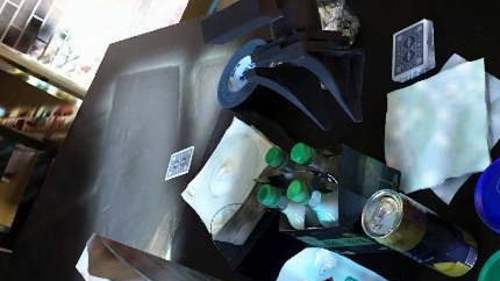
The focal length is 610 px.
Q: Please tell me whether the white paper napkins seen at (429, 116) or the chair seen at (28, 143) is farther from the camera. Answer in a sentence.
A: Comparing how far the white paper napkins seen at (429, 116) and the chair seen at (28, 143) are from the camera, the farther is the chair.
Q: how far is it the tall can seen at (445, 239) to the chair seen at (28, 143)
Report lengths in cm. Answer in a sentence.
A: From the tall can seen at (445, 239) to the chair seen at (28, 143) it is 180.8 centimetres.
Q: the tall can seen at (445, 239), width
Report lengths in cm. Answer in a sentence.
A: The real-world width of the tall can seen at (445, 239) is close to 5.4 centimetres.
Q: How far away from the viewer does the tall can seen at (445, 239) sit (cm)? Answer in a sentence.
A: The estimated depth of the tall can seen at (445, 239) from the camera is 66.2 centimetres.
